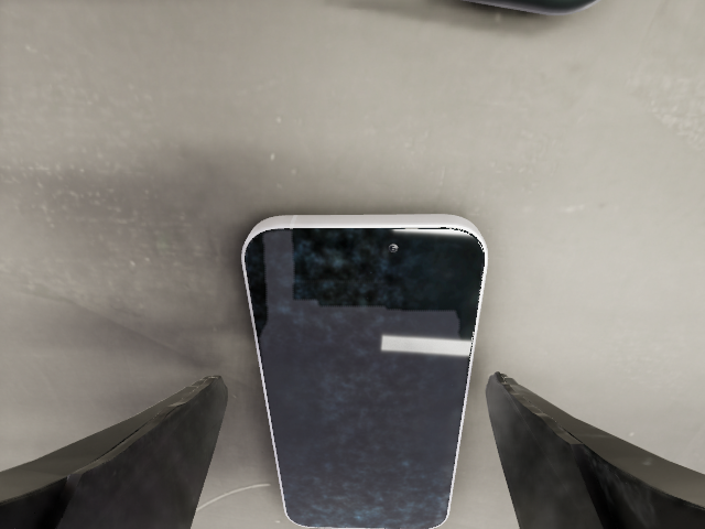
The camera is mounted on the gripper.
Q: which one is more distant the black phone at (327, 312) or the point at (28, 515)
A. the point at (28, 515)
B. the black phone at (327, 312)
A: B
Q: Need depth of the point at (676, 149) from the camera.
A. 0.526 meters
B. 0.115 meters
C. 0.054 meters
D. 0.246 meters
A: B
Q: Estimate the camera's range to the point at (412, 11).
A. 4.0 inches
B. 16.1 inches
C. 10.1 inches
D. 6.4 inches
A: A
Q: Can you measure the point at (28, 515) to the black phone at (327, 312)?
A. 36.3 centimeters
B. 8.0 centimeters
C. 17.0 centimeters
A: B
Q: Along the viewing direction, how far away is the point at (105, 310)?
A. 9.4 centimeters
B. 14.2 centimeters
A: B
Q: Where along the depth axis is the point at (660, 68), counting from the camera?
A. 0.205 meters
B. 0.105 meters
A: B
